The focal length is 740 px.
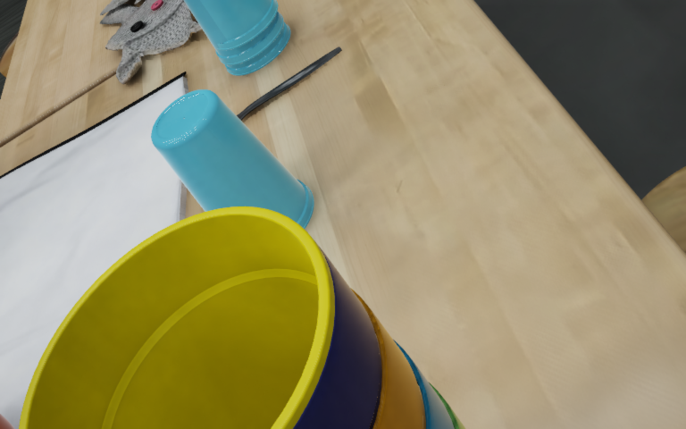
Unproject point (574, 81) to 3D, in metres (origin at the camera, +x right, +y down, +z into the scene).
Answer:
(0.612, -0.350, 1.966)

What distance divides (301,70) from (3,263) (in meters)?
0.344

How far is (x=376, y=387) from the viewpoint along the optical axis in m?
0.174

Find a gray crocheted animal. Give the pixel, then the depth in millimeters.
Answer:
[162,21], 897 millimeters

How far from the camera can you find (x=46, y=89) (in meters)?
0.962

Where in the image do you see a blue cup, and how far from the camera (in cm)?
(204, 126), 47.8 cm

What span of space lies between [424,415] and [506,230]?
0.875 ft

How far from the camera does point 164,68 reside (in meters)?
0.832

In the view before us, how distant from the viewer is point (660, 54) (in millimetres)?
1883

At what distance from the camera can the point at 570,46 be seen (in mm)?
2059

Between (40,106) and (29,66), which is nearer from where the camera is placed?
(40,106)

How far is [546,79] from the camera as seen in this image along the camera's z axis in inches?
79.68

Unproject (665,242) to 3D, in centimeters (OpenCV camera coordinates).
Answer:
(17.2, 1.5, 39.8)

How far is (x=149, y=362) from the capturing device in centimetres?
22.0

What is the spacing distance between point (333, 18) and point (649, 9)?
5.145 ft

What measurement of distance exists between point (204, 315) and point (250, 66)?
531 mm

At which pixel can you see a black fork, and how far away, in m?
(292, 80), 0.678 m

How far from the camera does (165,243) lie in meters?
0.208

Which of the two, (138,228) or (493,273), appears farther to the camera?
(138,228)

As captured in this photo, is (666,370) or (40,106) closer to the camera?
(666,370)
